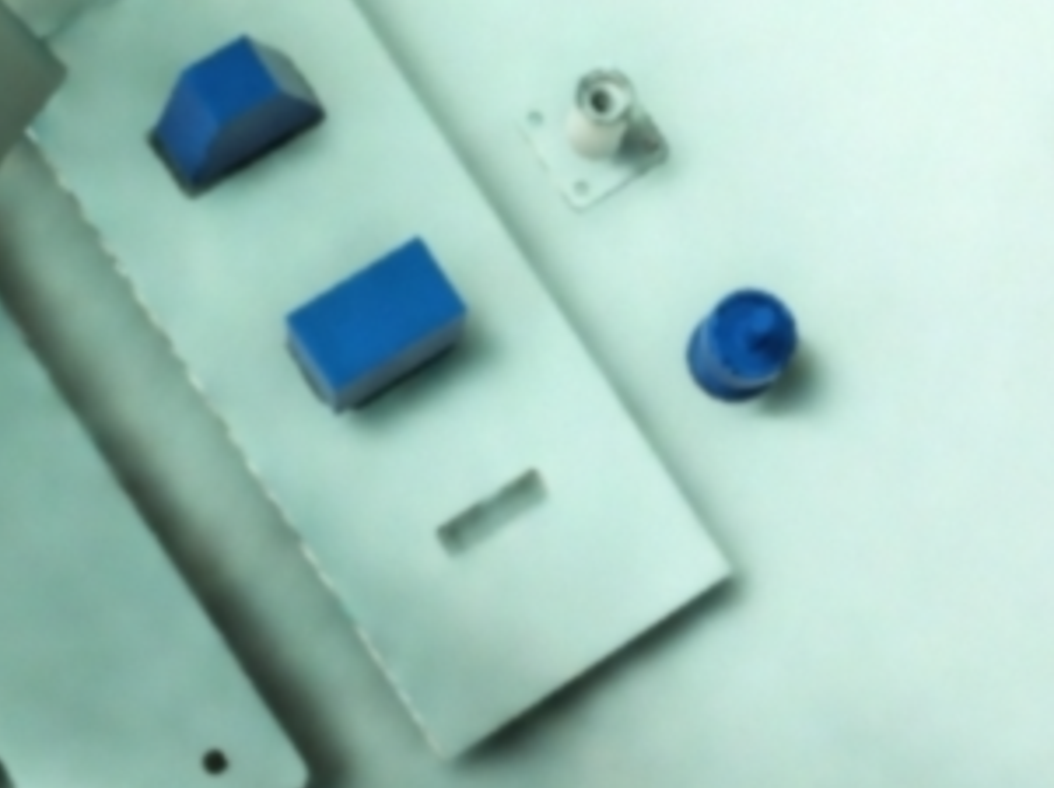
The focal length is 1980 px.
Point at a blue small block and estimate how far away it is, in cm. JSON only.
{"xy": [257, 75], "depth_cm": 26.4}
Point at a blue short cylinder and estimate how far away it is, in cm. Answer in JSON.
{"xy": [744, 337], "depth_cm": 27.9}
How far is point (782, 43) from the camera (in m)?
0.300
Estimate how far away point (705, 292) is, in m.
0.295
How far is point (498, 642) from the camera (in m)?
0.276
